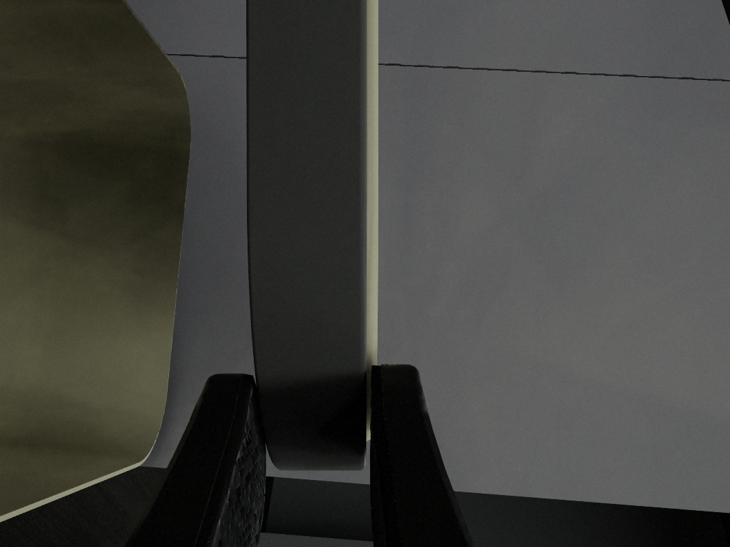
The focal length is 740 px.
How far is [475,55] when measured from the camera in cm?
69.4

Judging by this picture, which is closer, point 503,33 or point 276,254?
point 276,254

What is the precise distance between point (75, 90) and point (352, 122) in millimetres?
439

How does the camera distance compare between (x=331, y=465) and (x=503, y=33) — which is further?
(x=503, y=33)

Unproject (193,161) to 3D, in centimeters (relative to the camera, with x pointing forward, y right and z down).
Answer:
(61.5, -14.3, -9.3)

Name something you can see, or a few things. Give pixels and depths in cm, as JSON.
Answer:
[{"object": "box lid", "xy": [297, 228], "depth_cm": 9.2}]

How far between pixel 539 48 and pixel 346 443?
66.0 cm

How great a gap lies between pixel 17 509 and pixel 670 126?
0.57 m

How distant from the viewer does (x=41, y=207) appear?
48.6 cm

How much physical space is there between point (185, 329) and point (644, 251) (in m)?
0.34

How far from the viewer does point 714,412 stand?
47.8 cm

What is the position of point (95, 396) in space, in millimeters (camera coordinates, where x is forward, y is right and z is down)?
(471, -173, 79)

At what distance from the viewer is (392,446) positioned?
8.7 centimetres

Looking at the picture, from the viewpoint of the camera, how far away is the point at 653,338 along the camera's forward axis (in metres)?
0.51

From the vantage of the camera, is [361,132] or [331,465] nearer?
[361,132]

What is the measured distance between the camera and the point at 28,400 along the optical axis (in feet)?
1.54

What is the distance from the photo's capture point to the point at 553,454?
18.19 inches

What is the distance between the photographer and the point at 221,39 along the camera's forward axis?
0.71 meters
